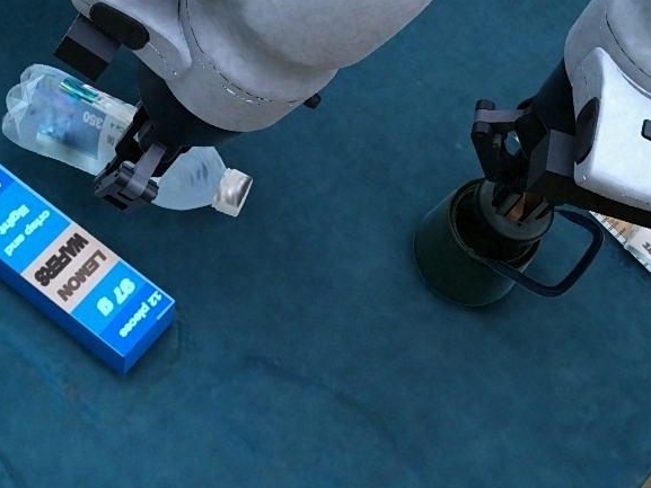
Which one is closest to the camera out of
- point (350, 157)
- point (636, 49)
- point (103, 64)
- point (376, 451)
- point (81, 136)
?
point (636, 49)

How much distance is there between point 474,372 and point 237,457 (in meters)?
0.19

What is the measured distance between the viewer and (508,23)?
85.2 centimetres

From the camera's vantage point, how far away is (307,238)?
0.72m

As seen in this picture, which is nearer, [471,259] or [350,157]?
[471,259]

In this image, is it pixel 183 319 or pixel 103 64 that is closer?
pixel 103 64

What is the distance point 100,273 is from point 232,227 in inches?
4.87

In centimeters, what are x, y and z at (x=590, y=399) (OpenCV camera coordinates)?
(20.8, 12.2, 72.0)

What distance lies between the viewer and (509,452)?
2.259 feet

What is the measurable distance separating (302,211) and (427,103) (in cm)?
15.8

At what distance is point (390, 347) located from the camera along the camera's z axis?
70.1 centimetres

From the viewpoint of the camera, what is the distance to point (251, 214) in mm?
719

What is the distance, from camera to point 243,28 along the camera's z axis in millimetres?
416

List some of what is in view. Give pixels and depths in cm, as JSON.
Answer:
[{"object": "clear water bottle", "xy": [40, 104], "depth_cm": 60.6}, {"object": "blue wafer box", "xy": [37, 229], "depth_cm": 62.7}, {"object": "dark green kettle", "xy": [451, 239], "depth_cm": 67.3}]

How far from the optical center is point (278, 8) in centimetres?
39.0

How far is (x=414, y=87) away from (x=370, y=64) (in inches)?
1.70

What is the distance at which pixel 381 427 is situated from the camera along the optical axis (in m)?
0.68

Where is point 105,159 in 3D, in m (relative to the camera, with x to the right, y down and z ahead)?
(-0.147, -0.057, 0.614)
